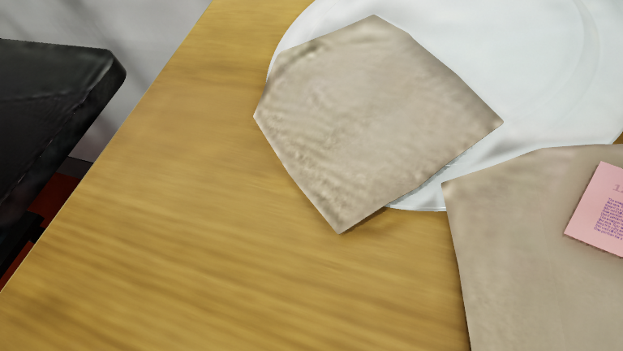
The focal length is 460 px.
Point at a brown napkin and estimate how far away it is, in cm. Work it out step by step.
Pixel: (345, 87)
Edge pixels: (284, 168), (434, 56)
Apparent size = √((434 - 284)² + (168 - 56)²) = 187 px
Real size ≈ 9.1 cm
Distance = focal length · real size / apparent size = 460 · 9.1 / 187 = 22.4 cm
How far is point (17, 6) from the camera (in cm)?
71.7
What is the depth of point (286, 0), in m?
0.309
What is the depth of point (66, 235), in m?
0.243
